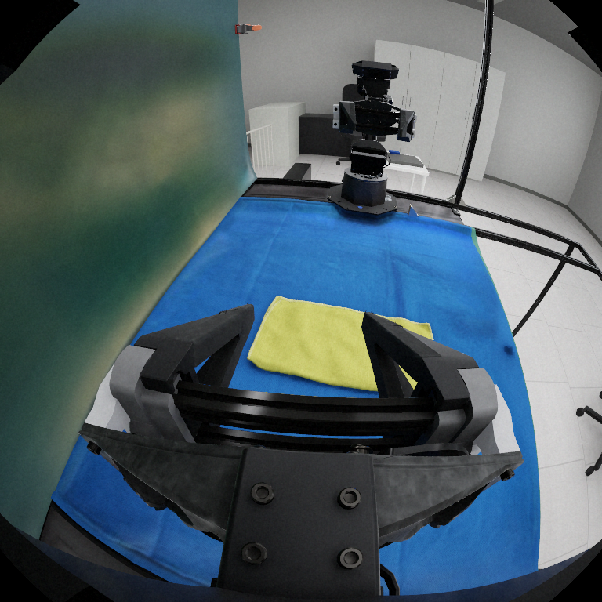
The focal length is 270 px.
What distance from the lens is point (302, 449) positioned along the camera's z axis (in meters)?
0.100

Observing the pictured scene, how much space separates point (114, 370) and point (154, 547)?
1.068 feet

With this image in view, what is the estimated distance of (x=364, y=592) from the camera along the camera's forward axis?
0.024m

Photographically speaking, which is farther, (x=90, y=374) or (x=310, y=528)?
(x=90, y=374)

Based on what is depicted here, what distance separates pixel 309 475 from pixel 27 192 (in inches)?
15.91

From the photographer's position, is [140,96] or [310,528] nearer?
[310,528]

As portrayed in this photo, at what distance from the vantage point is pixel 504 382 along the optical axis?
13.89 inches

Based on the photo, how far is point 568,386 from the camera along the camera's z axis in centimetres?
99.1

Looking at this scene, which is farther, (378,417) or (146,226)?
(146,226)

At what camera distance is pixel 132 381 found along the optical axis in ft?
0.239

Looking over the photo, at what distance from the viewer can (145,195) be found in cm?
42.1

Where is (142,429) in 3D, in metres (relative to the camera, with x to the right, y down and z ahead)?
(-0.058, 0.047, 0.079)

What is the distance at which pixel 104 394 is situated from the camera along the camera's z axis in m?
0.073

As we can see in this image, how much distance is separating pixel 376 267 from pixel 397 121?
307mm

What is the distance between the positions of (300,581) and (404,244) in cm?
67.1

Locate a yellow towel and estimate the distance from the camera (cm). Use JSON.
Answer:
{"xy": [296, 327], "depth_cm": 43.5}

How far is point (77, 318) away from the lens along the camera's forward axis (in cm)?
30.8

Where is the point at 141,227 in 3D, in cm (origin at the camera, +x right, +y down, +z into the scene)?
(-29.9, -13.7, 43.0)
